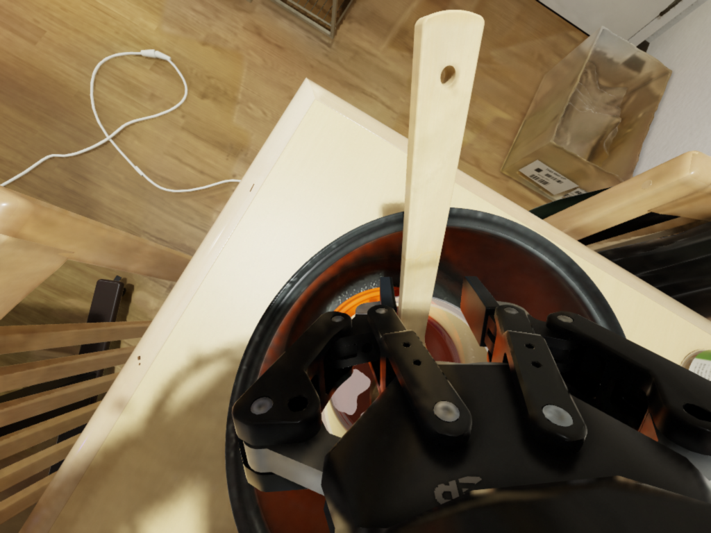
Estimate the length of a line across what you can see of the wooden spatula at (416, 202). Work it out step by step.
Real size: about 15.1 cm
Edge pixels: (397, 311), (452, 9)
Apparent size = sqrt((452 - 397)^2 + (311 - 9)^2) = 307 px
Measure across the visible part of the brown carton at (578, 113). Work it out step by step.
Real size: about 44.8 cm
Edge pixels: (535, 93), (642, 143)
Apparent size = sqrt((642 - 535)^2 + (143 - 93)^2) = 118 px
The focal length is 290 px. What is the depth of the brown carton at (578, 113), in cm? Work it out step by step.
Depth = focal length * real size / apparent size = 290 * 44.8 / 118 = 110.1 cm
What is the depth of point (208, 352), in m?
0.276
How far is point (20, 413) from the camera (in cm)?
29.6
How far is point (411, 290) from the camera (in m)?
0.184
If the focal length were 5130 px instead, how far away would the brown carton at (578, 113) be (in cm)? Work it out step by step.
Depth = focal length * real size / apparent size = 5130 * 44.8 / 118 = 1947.7 cm
